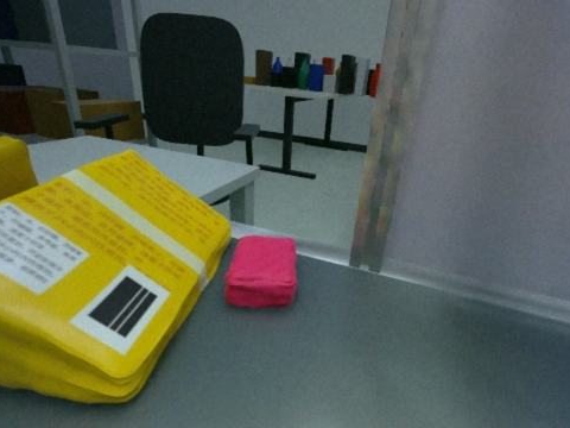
Compute the norm of the vector from point column 73, row 375 to the yellow packet located at column 30, row 291. Use a full sentence.
The direct distance between point column 73, row 375 and the yellow packet located at column 30, row 291 works out to 1.8 inches.
If you stretched a string from the pink packet located at column 272, row 281 straight to point column 276, row 321, how long would it be? Use a full sentence.
As the crow flies, the pink packet located at column 272, row 281 to point column 276, row 321 is 1.1 inches.
Roughly how much farther back than the yellow packet located at column 30, row 291 is the pink packet located at column 272, row 281? Use a full sentence.
Behind the yellow packet located at column 30, row 291, at a greater camera distance, sits the pink packet located at column 272, row 281, by 2.7 inches.
Find the distance between point column 404, row 174 and the camera. Use a full sentence.
Point column 404, row 174 has a depth from the camera of 11.2 inches.
Taking depth into account, what's the distance between point column 233, row 372 and point column 404, row 174? Use a full sentence.
Measured point to point, point column 233, row 372 and point column 404, row 174 are 8.4 inches apart.
Please give distance of point column 234, row 427 from point column 255, row 297. Use a full sentence.
The estimated distance from point column 255, row 297 to point column 234, row 427 is 3.4 inches.
